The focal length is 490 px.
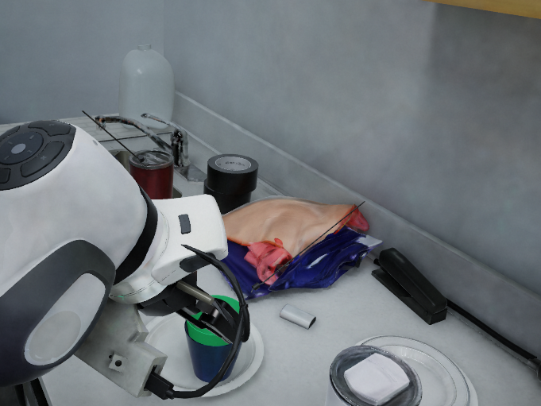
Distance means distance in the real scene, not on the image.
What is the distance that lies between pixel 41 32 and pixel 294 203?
1.477 m

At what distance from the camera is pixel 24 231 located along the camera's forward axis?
1.033 feet

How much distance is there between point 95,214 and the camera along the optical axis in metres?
0.345

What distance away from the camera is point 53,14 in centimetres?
192.9

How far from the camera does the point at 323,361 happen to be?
0.715m

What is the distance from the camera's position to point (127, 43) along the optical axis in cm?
214.8

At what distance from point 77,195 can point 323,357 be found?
1.640ft

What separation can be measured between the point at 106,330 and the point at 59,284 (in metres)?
0.125

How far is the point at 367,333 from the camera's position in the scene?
778 mm

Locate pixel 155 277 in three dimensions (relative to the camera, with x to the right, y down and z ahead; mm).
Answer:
(-99, 64, 424)

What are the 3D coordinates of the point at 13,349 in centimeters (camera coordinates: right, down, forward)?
(-16.0, 9.1, 31.0)

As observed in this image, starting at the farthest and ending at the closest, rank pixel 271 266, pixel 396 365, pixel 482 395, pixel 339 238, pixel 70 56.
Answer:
pixel 70 56
pixel 339 238
pixel 271 266
pixel 482 395
pixel 396 365

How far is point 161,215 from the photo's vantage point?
431mm

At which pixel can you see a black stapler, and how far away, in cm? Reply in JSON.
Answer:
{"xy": [414, 297], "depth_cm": 83.7}

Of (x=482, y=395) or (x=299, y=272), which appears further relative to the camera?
(x=299, y=272)

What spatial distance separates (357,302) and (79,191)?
613mm

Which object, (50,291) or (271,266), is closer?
(50,291)

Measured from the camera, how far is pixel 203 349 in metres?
0.614
